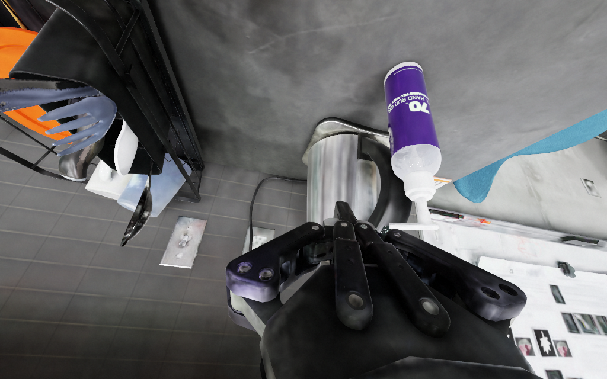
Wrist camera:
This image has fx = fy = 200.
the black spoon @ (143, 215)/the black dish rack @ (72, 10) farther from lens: the black spoon
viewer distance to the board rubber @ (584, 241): 0.865m
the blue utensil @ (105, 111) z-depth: 0.146m
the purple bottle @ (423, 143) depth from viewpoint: 0.196m
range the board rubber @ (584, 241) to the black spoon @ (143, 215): 1.555m
